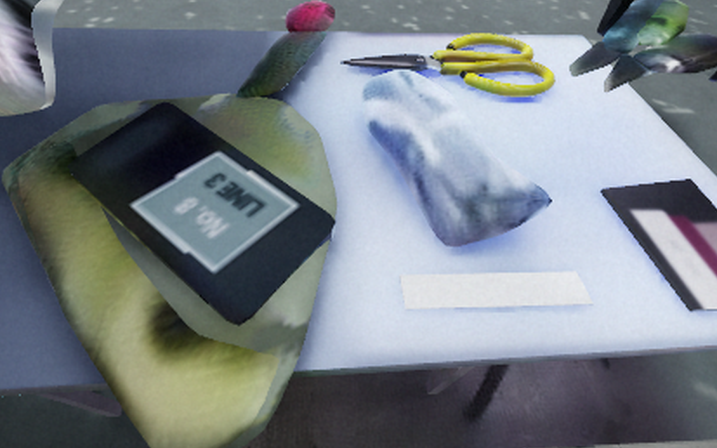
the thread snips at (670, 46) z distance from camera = 0.187 m.
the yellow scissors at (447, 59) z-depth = 0.334 m.
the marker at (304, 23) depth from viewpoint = 0.318 m.
